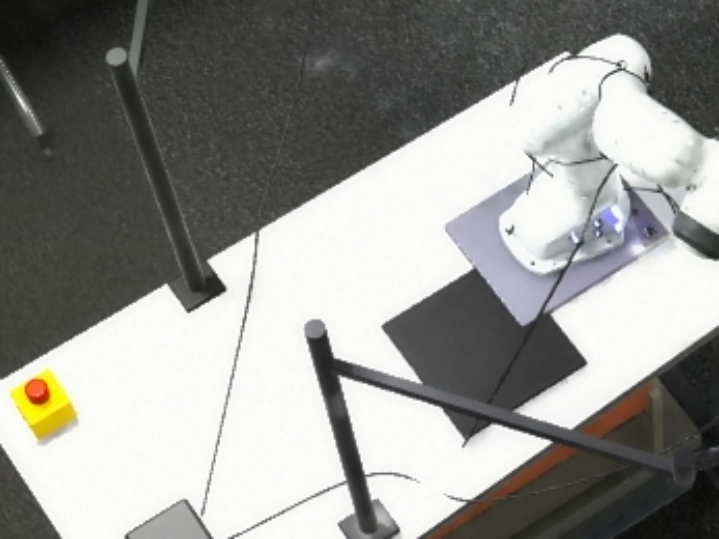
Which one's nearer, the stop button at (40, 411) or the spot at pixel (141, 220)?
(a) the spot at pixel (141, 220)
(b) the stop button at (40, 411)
b
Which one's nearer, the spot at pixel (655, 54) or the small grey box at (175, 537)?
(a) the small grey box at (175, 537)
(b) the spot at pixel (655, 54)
a
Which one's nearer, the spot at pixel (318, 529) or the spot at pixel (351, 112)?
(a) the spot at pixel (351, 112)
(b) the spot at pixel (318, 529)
b
